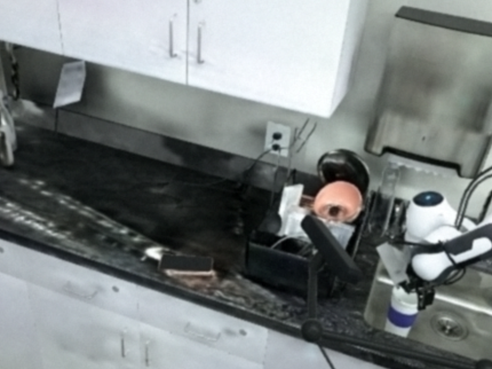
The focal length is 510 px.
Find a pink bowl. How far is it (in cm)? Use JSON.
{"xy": [332, 190], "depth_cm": 155.9}
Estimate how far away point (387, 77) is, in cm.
135.2
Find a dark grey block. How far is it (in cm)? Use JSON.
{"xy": [182, 261], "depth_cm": 145.7}
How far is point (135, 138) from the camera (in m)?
1.94
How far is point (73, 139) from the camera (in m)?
2.01
